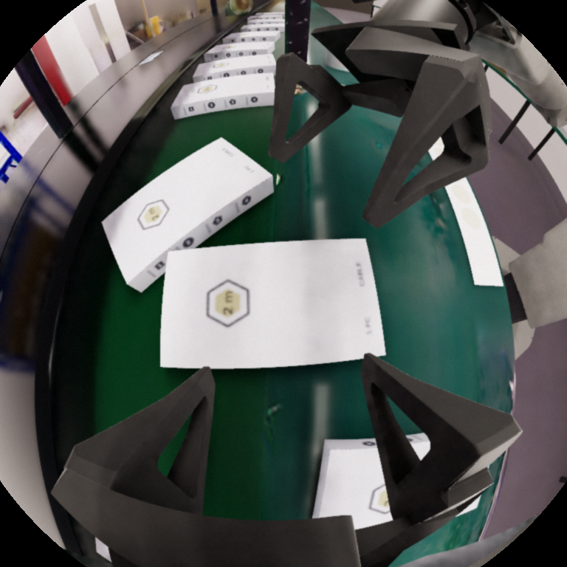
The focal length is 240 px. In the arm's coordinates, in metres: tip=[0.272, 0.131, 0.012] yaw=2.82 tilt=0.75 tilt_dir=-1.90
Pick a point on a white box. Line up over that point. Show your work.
White box: pixel (263, 299)
Going straight down, the gripper lands at: (285, 367)
Gap right in the picture ≈ -0.016 m
Gap up in the picture ≈ 0.057 m
Picture right, in the arm's axes = (cos(yaw), sin(yaw)) = (cos(2.82), sin(2.82)) = (-0.949, 0.316)
Picture up, in the arm's axes = (-sin(yaw), cos(yaw)) = (-0.316, -0.949)
Move = gap right * picture right + gap up * picture up = -0.016 * (-0.949, 0.316) + 0.057 * (-0.316, -0.949) = (-0.003, -0.059) m
Goal = tip + move = (0.272, 0.131) + (-0.003, -0.059) = (0.269, 0.072) m
Distance to move = sqrt((-0.003)^2 + (-0.059)^2) = 0.059 m
Lined up already (within 0.02 m)? 0.059 >= 0.02, so no
